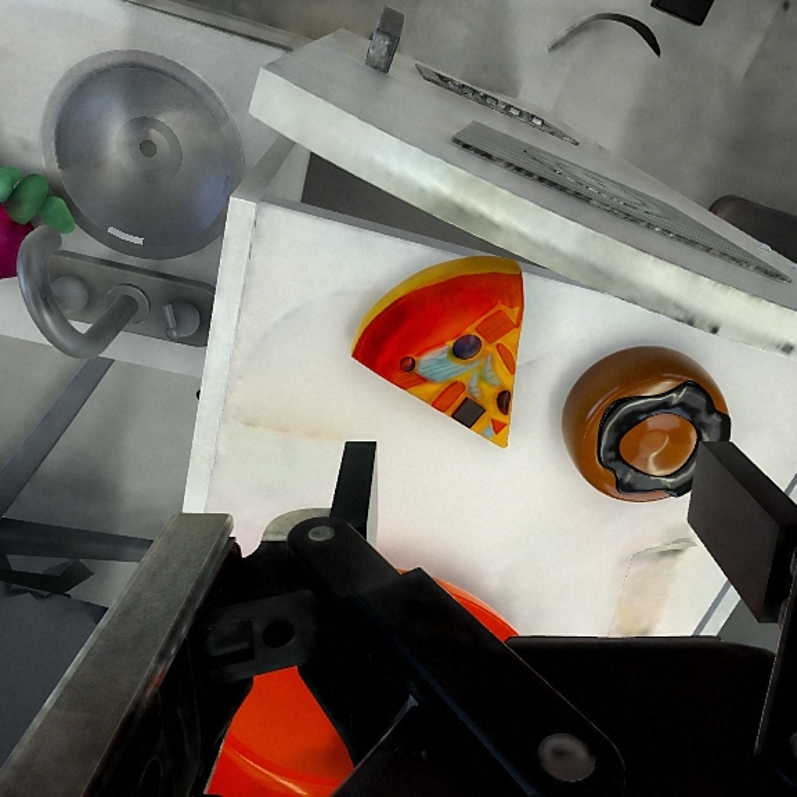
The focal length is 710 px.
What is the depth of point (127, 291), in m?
0.61
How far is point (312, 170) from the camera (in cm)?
46.6
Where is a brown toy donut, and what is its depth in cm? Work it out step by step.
Location: (642, 403)
Edge pixels: (593, 488), (692, 358)
Apparent size = √((692 − 593)² + (488 − 358)²) = 163 px
Real size ≈ 5.9 cm
Distance from the camera = focal length × real size ÷ apparent size = 710 × 5.9 ÷ 163 = 25.7 cm
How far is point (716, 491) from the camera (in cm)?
15.0
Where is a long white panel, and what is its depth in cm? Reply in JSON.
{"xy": [469, 158], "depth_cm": 21.9}
